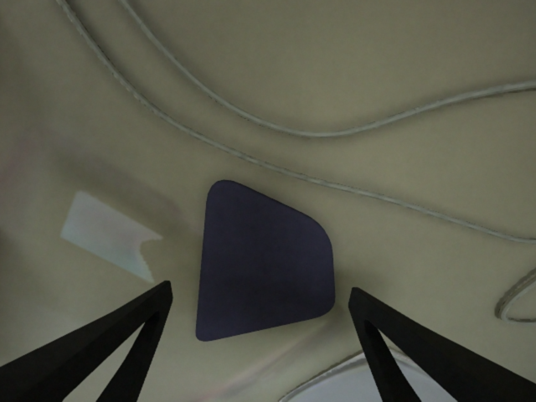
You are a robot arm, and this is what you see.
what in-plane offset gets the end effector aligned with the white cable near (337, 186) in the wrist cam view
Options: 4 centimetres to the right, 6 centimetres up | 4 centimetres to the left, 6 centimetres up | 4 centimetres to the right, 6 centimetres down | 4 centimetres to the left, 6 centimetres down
4 centimetres to the right, 6 centimetres up

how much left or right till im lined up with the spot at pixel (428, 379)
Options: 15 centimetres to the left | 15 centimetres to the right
15 centimetres to the right

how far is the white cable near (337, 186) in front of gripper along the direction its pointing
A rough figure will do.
2 centimetres

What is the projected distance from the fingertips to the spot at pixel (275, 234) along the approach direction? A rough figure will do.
2 centimetres

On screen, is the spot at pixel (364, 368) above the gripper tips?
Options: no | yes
no

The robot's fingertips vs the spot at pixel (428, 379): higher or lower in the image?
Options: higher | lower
higher

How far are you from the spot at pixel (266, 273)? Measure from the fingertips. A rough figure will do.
3 centimetres

